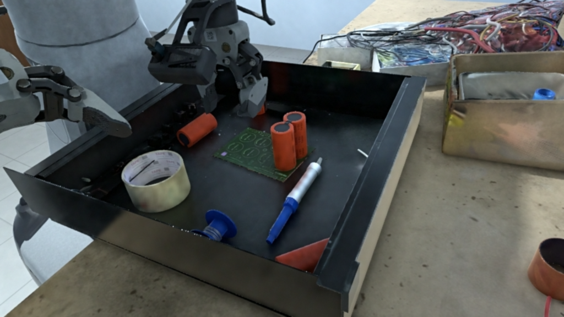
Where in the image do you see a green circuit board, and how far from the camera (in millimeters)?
(247, 146), 654 millimeters

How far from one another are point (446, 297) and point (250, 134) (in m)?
0.42

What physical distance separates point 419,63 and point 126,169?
61.6 centimetres

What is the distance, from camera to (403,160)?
22.09 inches

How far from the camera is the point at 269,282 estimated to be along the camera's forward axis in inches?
14.61

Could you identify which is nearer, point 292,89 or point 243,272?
point 243,272

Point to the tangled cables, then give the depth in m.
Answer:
(521, 36), 0.726 m

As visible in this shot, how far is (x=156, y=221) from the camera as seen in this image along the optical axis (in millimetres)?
403

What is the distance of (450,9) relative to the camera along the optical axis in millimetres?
1205

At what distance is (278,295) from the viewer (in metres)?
0.38

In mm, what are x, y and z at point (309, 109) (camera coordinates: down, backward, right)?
(-99, -743, 55)

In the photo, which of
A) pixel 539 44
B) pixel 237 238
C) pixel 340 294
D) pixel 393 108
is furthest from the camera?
pixel 539 44

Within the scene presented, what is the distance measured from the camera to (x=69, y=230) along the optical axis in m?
1.05

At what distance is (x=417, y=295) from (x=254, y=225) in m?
0.22

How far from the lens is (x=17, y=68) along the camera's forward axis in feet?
0.92

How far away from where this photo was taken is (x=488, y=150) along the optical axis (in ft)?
1.86

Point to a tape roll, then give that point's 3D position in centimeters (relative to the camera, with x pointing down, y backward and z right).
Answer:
(147,195), at (5.2, -51.9, -19.0)

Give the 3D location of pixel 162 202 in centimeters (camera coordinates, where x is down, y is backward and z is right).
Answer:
(6.3, -53.1, -17.3)

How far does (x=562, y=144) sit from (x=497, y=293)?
0.865 ft

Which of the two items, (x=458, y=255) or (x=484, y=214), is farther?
(x=484, y=214)
